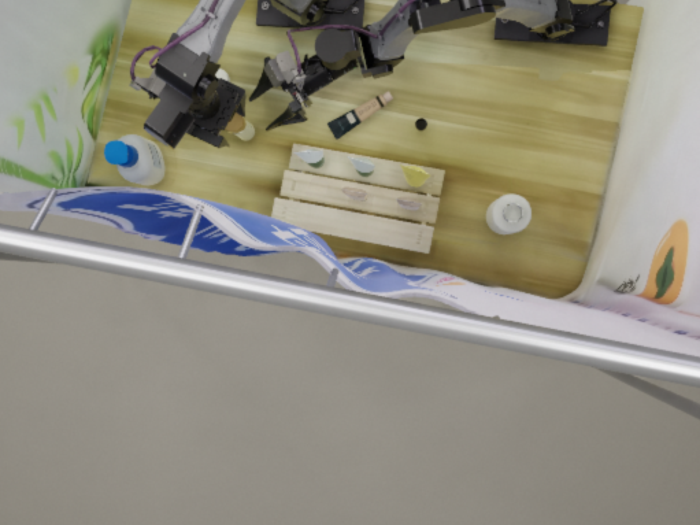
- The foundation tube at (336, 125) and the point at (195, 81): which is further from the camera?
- the foundation tube at (336, 125)
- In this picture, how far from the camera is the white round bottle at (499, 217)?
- 1.42 metres
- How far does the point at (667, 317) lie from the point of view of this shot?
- 0.94 metres
